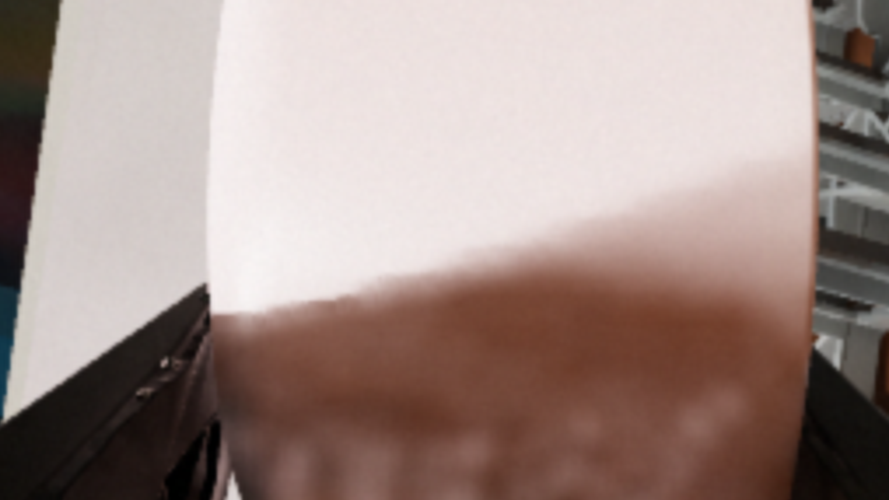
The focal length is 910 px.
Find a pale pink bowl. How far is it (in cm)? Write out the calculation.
Position in the image: (621, 284)
Endpoints: (210, 188), (818, 188)
Apparent span = 818 - 210 = 608 px
Physical span ~ 4.7 cm
Depth = focal length * physical span / apparent span = 910 * 4.7 / 608 = 7.0 cm
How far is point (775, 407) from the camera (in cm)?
6.4
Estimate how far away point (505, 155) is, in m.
0.07
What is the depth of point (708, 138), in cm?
6.4
